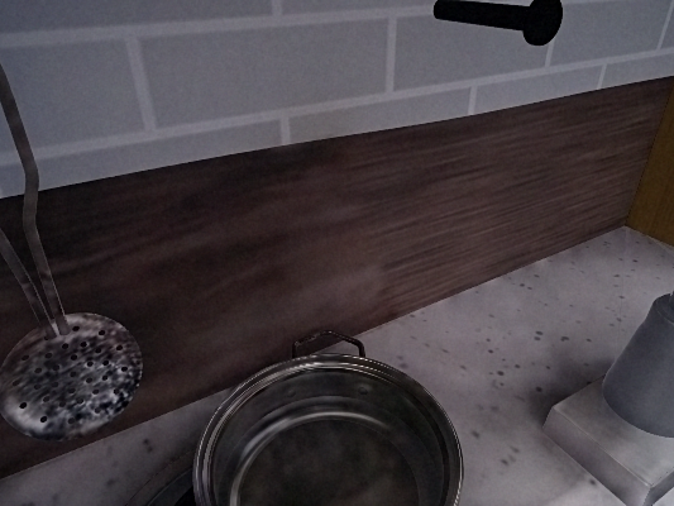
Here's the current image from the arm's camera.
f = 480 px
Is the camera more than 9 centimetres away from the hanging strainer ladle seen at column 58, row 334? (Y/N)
Y
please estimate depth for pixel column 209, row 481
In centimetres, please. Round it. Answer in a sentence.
Relative to the camera, pixel column 209, row 481 sits at a depth of 17 centimetres.
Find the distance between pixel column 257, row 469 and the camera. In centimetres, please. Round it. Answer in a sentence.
Pixel column 257, row 469 appears at a camera distance of 21 centimetres.
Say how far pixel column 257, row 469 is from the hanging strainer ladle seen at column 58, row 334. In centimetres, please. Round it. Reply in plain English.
Straight-line distance, pixel column 257, row 469 to the hanging strainer ladle seen at column 58, row 334: 10 centimetres.
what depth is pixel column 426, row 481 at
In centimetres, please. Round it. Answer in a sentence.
The distance between the lens and pixel column 426, row 481 is 20 centimetres.
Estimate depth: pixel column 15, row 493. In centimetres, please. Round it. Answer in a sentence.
Pixel column 15, row 493 is at a depth of 22 centimetres.
